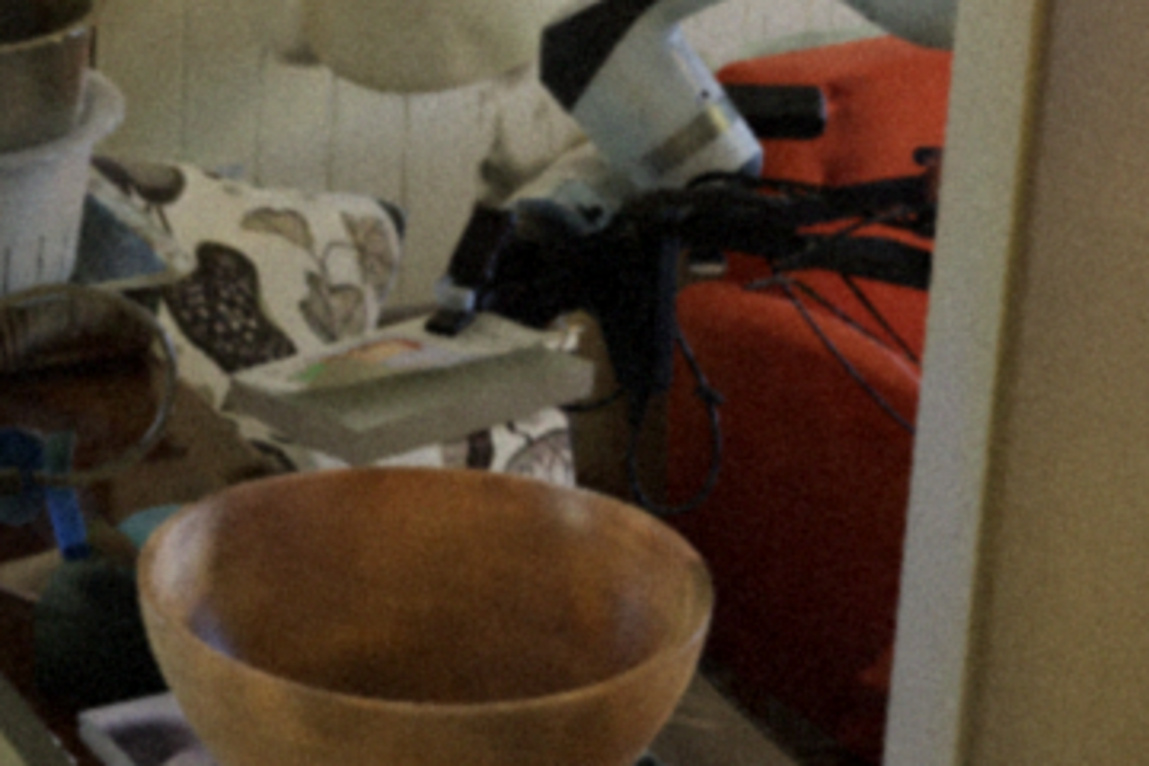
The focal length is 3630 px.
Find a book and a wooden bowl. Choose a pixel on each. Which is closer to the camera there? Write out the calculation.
Book: at (473, 368), depth ≈ 227.9 cm
Wooden bowl: at (400, 662), depth ≈ 190.7 cm
Depths: 190.7 < 227.9
Closer to the camera: wooden bowl
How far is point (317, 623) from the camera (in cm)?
189.9
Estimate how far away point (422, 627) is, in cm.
191.3
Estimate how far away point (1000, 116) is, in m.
1.335
